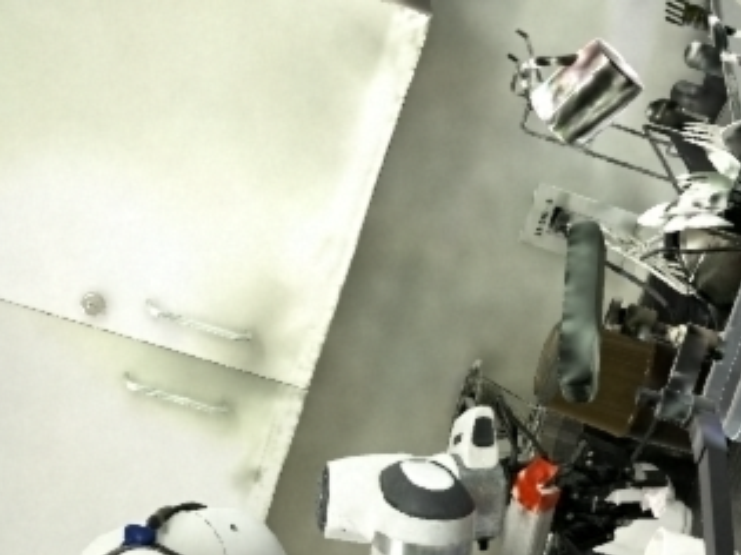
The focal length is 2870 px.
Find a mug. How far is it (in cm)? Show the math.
Position in the image: (575, 99)
Opposite edges: (541, 119), (611, 49)
Apparent size = √((611 − 541)² + (119 − 49)²) = 99 px
Real size ≈ 9.5 cm
Distance from the camera = focal length × real size ÷ apparent size = 2870 × 9.5 ÷ 99 = 275.4 cm
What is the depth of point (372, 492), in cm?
272.2
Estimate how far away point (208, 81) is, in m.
2.750
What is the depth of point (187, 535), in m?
2.512
